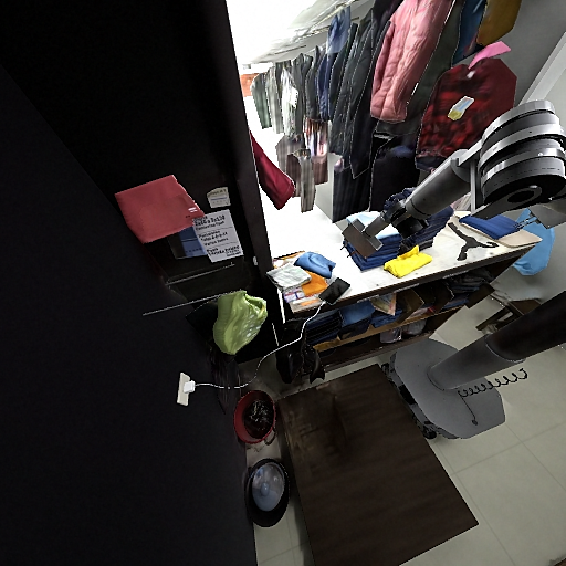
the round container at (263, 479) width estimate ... 19.9 cm.
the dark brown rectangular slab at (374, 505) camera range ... 105.9 cm.
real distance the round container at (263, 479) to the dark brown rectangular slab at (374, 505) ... 68.3 cm.
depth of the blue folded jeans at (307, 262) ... 91.6 cm.
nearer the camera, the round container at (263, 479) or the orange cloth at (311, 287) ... The orange cloth.
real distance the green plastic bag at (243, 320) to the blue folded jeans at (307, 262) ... 43.2 cm.
